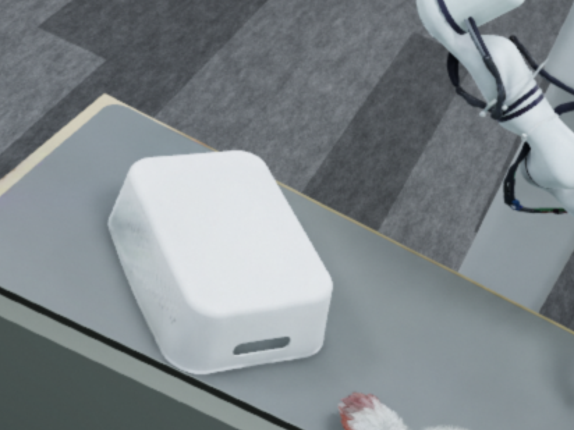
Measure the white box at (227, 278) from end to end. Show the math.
True span ≈ 28.6 cm
Opposite edges: (166, 156), (270, 363)
Span in pixels = √((270 − 166)² + (363 − 156)²) = 232 px
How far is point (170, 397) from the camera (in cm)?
64.7
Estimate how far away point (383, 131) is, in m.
3.12
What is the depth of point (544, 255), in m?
1.98
